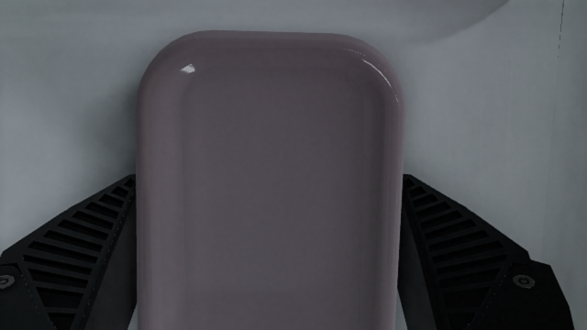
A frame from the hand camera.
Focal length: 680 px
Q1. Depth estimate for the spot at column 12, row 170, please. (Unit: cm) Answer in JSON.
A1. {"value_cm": 21.6}

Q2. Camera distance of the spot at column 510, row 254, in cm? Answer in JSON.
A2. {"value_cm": 15.7}

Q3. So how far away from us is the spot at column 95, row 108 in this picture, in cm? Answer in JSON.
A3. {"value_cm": 21.3}

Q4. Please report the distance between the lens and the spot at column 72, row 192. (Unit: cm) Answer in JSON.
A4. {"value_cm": 21.7}

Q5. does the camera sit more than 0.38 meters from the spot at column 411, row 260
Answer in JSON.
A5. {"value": false}

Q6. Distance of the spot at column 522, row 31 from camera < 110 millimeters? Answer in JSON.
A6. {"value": false}

